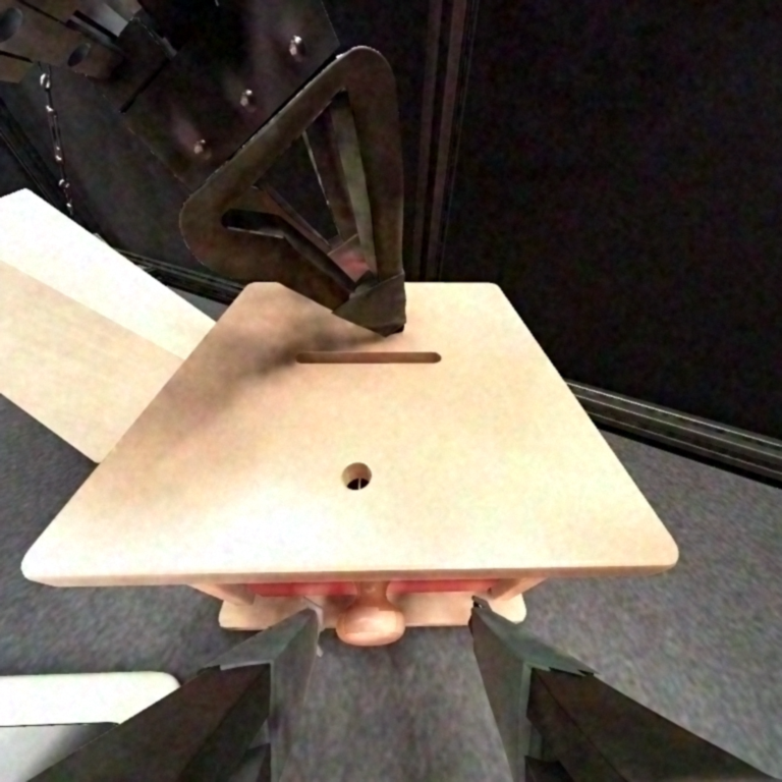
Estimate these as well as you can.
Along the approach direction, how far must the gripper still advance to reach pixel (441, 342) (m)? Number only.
0.017

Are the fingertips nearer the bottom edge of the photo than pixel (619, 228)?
yes

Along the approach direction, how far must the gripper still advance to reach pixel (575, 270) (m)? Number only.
0.090

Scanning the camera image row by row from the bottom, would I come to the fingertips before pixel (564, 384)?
yes

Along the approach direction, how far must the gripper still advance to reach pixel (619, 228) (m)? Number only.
0.063

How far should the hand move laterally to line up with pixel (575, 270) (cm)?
right by 13.6

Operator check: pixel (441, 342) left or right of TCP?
right

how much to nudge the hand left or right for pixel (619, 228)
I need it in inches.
right by 5.8

